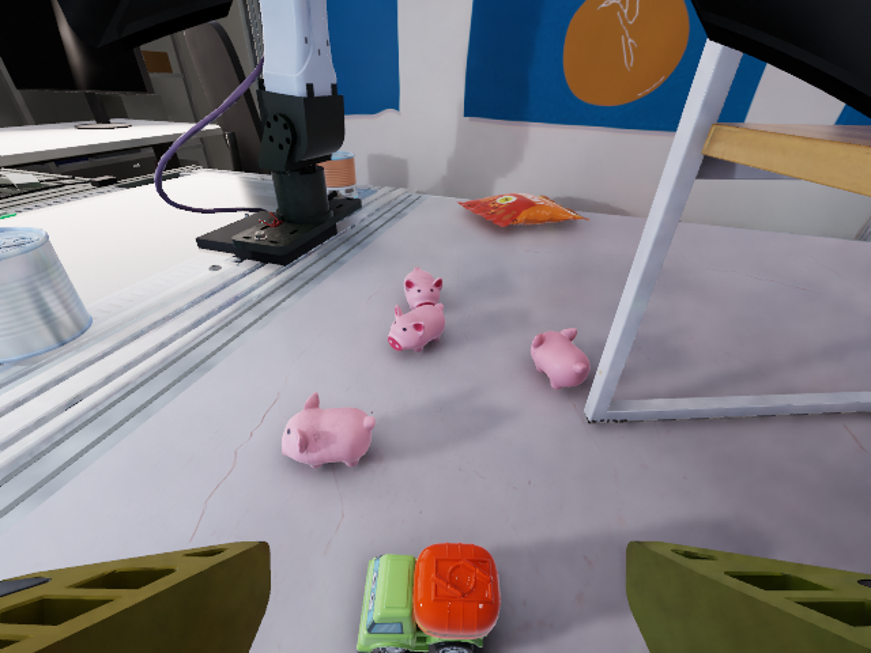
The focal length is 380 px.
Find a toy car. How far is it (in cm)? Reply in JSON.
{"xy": [438, 595], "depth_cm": 12.4}
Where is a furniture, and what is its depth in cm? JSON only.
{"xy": [700, 153], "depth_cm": 15.2}
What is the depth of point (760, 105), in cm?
56.4
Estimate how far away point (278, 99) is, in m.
0.390
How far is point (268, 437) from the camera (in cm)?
22.3
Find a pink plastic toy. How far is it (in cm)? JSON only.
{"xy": [560, 355], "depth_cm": 25.2}
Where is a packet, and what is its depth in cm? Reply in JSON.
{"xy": [534, 210], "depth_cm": 53.6}
